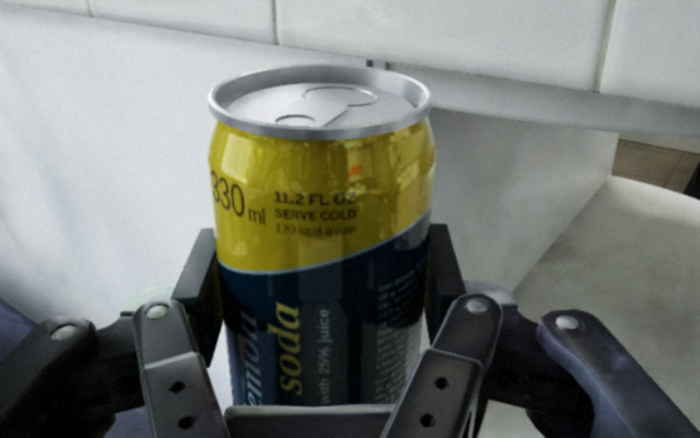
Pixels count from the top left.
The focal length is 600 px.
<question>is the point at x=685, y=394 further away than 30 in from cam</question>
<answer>no</answer>
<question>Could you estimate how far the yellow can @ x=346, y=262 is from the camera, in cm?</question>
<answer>13.5 cm</answer>
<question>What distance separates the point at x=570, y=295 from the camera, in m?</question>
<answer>0.553 m</answer>
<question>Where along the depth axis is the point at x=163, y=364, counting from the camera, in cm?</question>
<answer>11.3 cm</answer>
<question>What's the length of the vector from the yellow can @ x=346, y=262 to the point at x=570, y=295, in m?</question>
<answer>0.468 m</answer>
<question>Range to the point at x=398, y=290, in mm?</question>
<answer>147 mm</answer>
